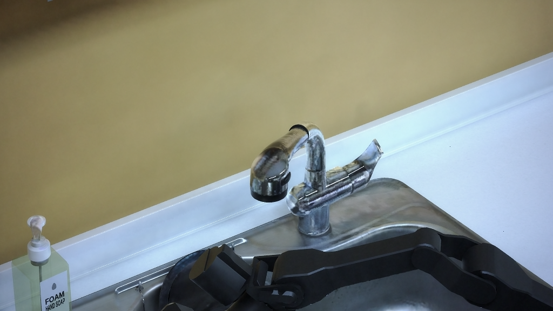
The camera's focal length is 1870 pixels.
What's the z-distance of the silver faucet seen at (307, 198) from the camera, in centimeters?
Answer: I'd estimate 290 centimetres.
how far is it pixel (218, 183) to the silver faucet seen at (307, 198)
Answer in centimeters.
Answer: Approximately 15 centimetres.
Camera-to-soap dispenser bottle seen at (40, 285) range, in centimeters?
Answer: 265 centimetres.
Pixel (218, 183) closer than 200 centimetres to the lens? True or false?
Answer: False.
